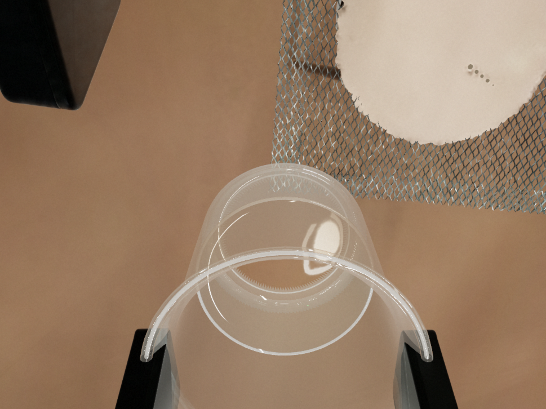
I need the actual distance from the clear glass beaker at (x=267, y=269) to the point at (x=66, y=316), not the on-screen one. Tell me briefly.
About 30.9 centimeters.

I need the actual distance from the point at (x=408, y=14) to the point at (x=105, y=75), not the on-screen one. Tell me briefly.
About 20.7 centimeters.

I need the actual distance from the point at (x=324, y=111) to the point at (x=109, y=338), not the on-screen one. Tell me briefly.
About 23.3 centimeters.

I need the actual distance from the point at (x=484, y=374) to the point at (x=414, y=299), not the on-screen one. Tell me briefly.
About 8.9 centimeters.

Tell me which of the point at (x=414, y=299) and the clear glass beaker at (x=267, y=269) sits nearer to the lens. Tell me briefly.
The clear glass beaker at (x=267, y=269) is nearer.

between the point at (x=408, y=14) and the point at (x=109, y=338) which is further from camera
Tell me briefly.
My answer is the point at (x=109, y=338).

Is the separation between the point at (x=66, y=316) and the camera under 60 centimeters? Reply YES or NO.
YES.

